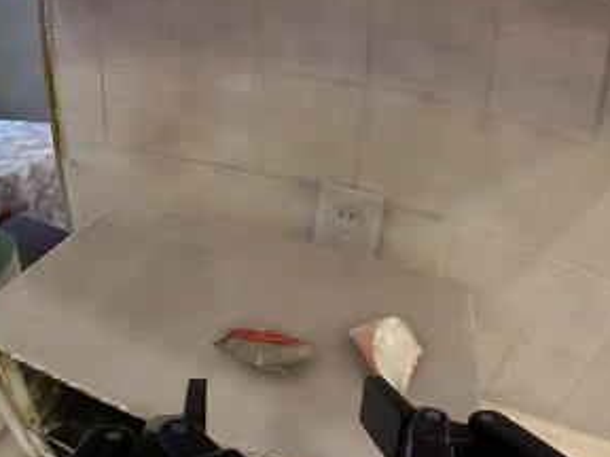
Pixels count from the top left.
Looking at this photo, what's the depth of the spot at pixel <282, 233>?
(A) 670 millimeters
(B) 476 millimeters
(B)
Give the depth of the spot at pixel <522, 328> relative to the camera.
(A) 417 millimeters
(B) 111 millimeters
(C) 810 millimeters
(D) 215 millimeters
(A)
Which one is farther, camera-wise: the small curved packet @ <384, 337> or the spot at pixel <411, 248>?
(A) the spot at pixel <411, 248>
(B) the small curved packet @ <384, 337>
(A)
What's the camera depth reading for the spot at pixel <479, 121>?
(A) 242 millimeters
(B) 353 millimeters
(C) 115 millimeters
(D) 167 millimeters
(B)
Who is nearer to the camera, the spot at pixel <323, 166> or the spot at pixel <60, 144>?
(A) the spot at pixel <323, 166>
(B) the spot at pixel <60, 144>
(A)
